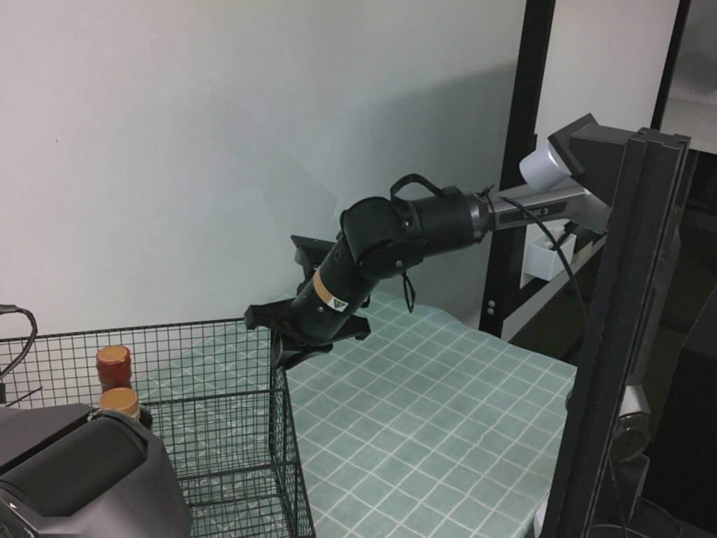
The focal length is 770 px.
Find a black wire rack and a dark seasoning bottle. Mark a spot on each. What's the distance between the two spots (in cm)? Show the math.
Black wire rack: pixel (296, 520), depth ≈ 83.4 cm
Dark seasoning bottle: pixel (118, 360), depth ≈ 71.9 cm
Offset across the image ≈ 24.5 cm
Depth offset = 83.4 − 71.9 = 11.5 cm
Distance = √(offset across the image² + depth offset²) = √(24.5² + 11.5²) = 27.1 cm
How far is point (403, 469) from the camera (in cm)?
102.4
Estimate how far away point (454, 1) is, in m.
1.65
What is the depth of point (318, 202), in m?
1.45
